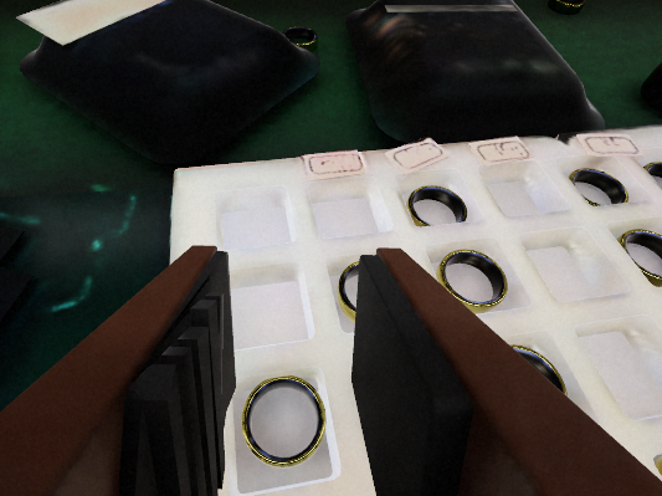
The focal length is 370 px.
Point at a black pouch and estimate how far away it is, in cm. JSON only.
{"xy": [165, 62], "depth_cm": 17.4}
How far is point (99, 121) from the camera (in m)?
0.177
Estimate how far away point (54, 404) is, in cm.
2.6
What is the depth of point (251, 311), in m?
0.128
